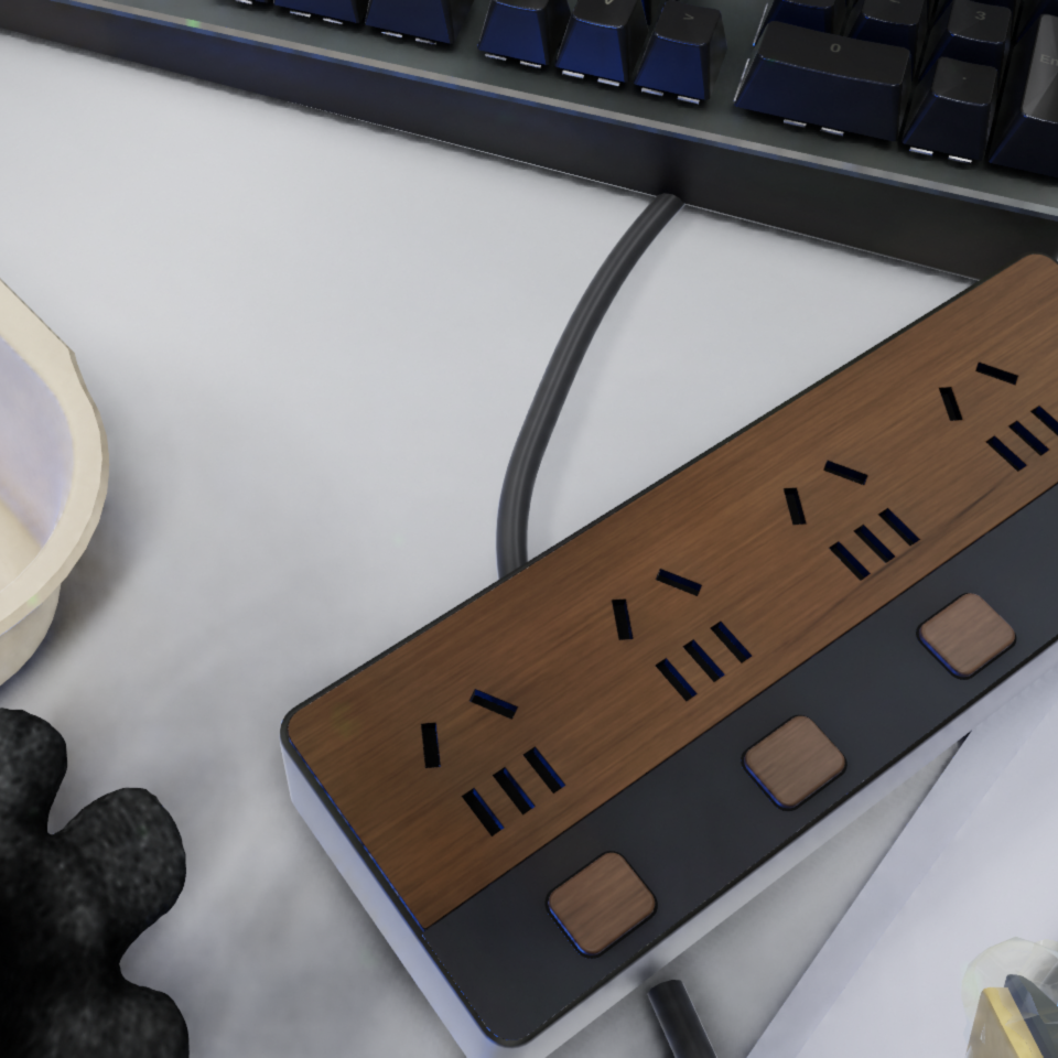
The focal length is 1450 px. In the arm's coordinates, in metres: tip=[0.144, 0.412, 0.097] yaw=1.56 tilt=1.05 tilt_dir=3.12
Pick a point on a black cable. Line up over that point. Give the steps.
Black cable: at (677, 1001)
Spot straight below the gripper: below the image
Offset right in the image ≈ 0.048 m
Offset up in the image ≈ 0.037 m
Image right, in the arm's axes = (cos(yaw), sin(yaw)) = (cos(1.56), sin(1.56)) = (0.011, 1.000)
Image up, in the arm's axes = (-sin(yaw), cos(yaw)) = (-1.000, 0.011)
Move = offset right * image right + offset up * image up = 0.048 * (0.011, 1.000) + 0.037 * (-1.000, 0.011) = (-0.036, 0.048) m
Target = tip + move = (0.144, 0.412) + (-0.036, 0.048) = (0.108, 0.460) m
Length of the move = sqrt((-0.036)^2 + 0.048^2) = 0.060 m
Already lined up (within 0.02 m)? 0.060 >= 0.02, so no
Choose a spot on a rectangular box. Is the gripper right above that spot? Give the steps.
Rectangular box: at (725, 721)
Spot straight below the gripper: below the image
Offset right in the image ≈ 0.054 m
Offset up in the image ≈ 0.077 m
Image right, in the arm's axes = (cos(yaw), sin(yaw)) = (cos(1.56), sin(1.56)) = (0.011, 1.000)
Image up, in the arm's axes = (-sin(yaw), cos(yaw)) = (-1.000, 0.011)
Move = offset right * image right + offset up * image up = 0.054 * (0.011, 1.000) + 0.077 * (-1.000, 0.011) = (-0.076, 0.055) m
Target = tip + move = (0.144, 0.412) + (-0.076, 0.055) = (0.068, 0.467) m
Length of the move = sqrt((-0.076)^2 + 0.055^2) = 0.094 m
Lined up (within 0.02 m)? 0.094 >= 0.02, so no
